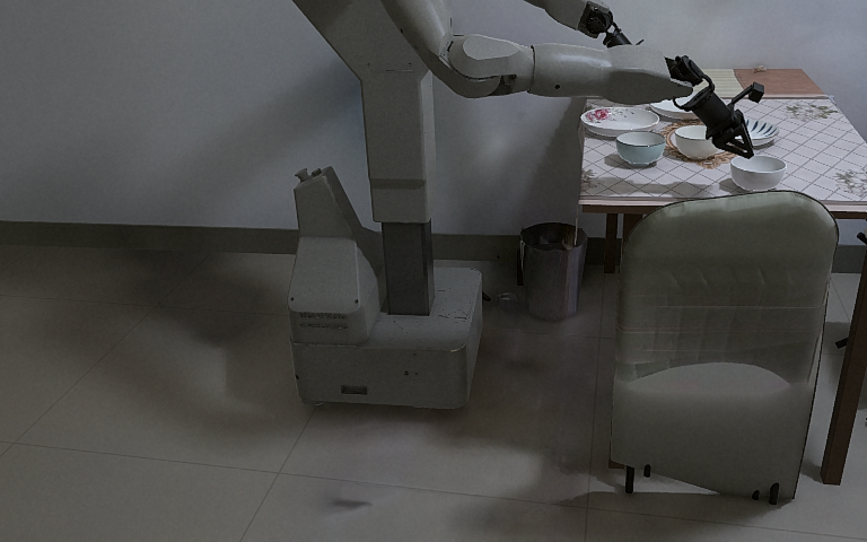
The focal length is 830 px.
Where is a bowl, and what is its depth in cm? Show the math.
Pixel: (639, 142)
Edge pixels: (616, 148), (664, 148)
Size in pixels = 664 − 616 = 48 px
Actual size ≈ 11.2 cm
Depth = focal length × actual size / size in pixels = 830 × 11.2 / 48 = 193.7 cm
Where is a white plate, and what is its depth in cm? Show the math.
Pixel: (604, 123)
Edge pixels: (582, 121), (658, 121)
Size in pixels = 658 − 582 = 76 px
Actual size ≈ 20.5 cm
Depth = focal length × actual size / size in pixels = 830 × 20.5 / 76 = 223.9 cm
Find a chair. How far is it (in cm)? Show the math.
Pixel: (753, 273)
Edge pixels: (615, 334), (821, 350)
Size in pixels = √((821 − 615)² + (350 − 334)²) = 207 px
Actual size ≈ 41.1 cm
Depth = focal length × actual size / size in pixels = 830 × 41.1 / 207 = 164.8 cm
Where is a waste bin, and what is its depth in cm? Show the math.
Pixel: (555, 286)
Edge pixels: (553, 222), (553, 319)
Size in pixels = 319 − 222 = 97 px
Actual size ≈ 34.2 cm
Depth = focal length × actual size / size in pixels = 830 × 34.2 / 97 = 292.6 cm
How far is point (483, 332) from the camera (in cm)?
277.9
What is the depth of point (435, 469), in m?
2.174
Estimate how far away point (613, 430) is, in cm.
193.0
